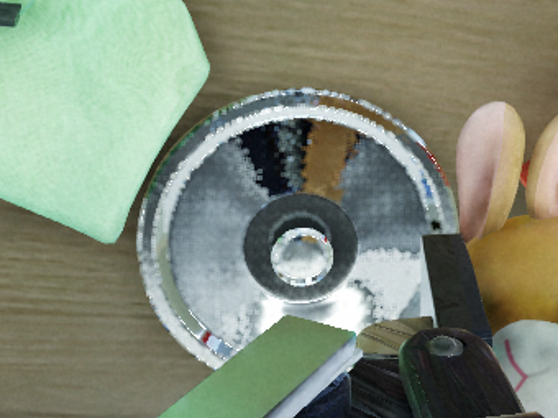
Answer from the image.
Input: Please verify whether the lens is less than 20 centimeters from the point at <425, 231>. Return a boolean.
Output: False
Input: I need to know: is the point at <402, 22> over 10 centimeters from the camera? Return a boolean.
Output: True
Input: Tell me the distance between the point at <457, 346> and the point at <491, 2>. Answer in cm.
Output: Around 18.1 centimeters.
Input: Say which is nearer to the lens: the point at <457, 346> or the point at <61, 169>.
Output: The point at <457, 346>.
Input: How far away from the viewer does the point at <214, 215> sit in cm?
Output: Around 29.6 centimeters.
